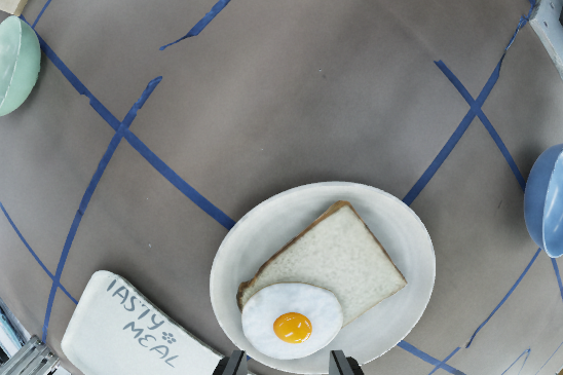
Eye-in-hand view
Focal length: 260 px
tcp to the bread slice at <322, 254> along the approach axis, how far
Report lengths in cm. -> The bread slice at <322, 254>: 6.8 centimetres.
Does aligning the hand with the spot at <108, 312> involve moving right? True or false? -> false
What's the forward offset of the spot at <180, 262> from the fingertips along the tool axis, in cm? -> I'd say 9.1 centimetres.
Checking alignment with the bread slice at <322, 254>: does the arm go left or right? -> Hmm, right.
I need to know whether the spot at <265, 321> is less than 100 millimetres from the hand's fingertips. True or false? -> true
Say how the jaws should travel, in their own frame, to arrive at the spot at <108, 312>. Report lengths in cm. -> Move 21.5 centimetres to the left, 3.0 centimetres down and 11.1 centimetres forward.
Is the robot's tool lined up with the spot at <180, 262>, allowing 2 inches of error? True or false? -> false
